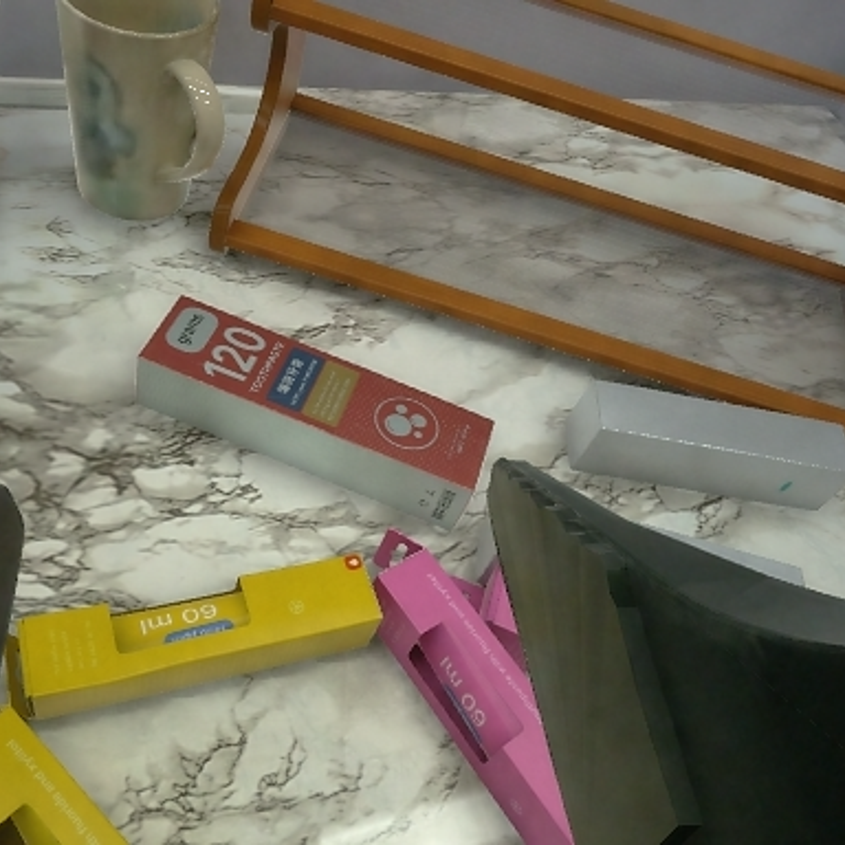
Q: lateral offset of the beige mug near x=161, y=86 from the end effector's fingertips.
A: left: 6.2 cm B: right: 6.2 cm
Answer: A
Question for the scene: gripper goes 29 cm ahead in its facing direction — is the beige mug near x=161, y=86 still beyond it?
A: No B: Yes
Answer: B
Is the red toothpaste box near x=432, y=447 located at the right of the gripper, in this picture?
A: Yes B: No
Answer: A
